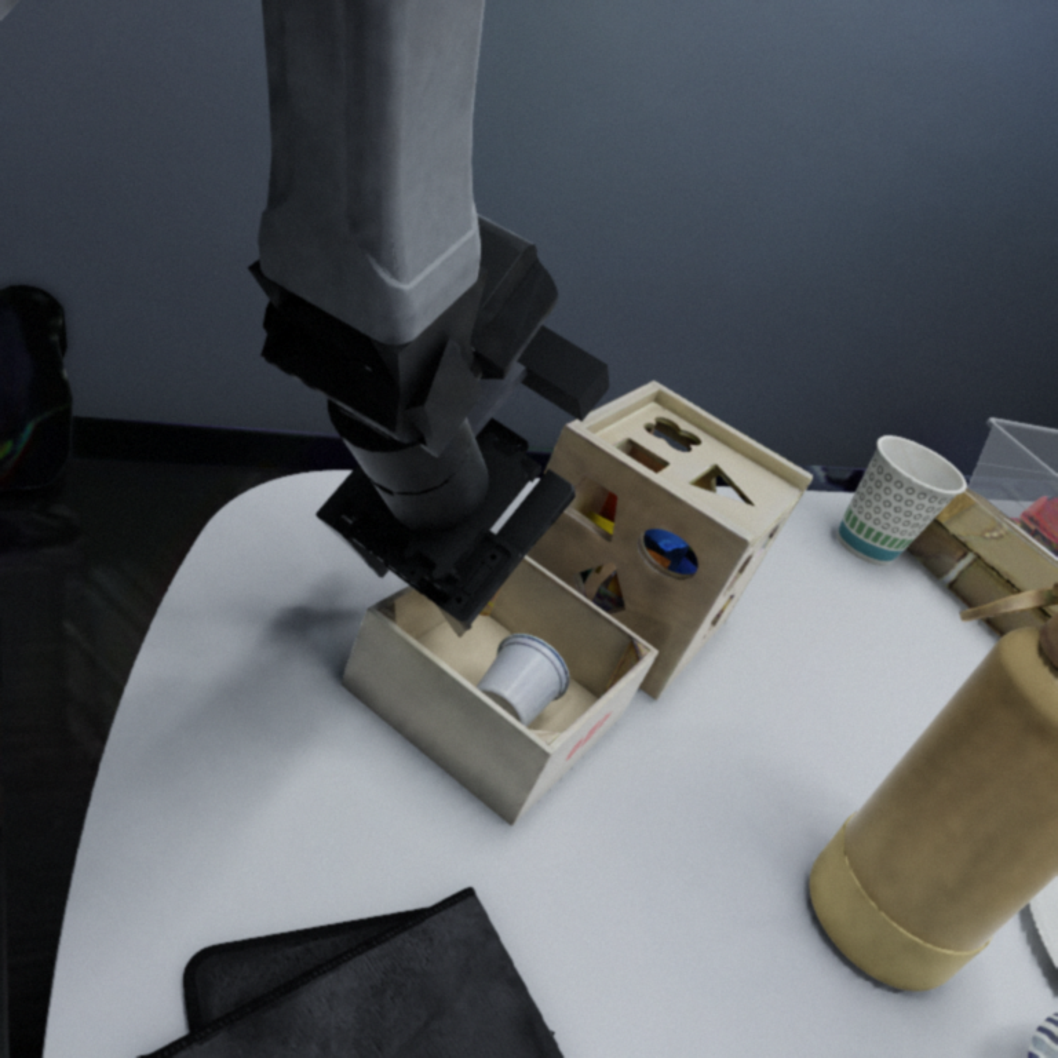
Question: What does the paper cup located at (875, 517) measure across? Answer in metres. A rough figure will do.
Answer: 0.07

Question: Depth check: which is nearer the camera, the tan water bottle located at (905, 901) or the paper cup located at (875, 517)?
Answer: tan water bottle

Question: Roughly how long would you say the paper cup located at (875, 517) is? Answer in metres. A rough figure will do.
Answer: 0.12

